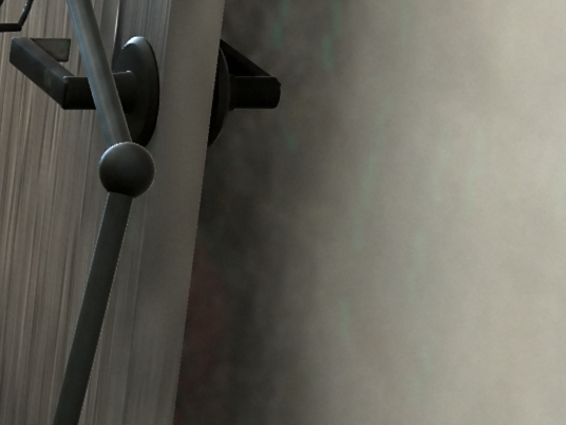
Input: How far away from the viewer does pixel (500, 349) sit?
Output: 287cm.
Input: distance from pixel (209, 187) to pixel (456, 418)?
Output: 45cm.
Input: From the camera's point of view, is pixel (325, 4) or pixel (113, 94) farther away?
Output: Pixel (325, 4).
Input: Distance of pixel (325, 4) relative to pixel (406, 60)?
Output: 14cm.
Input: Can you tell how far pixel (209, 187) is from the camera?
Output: 329cm.
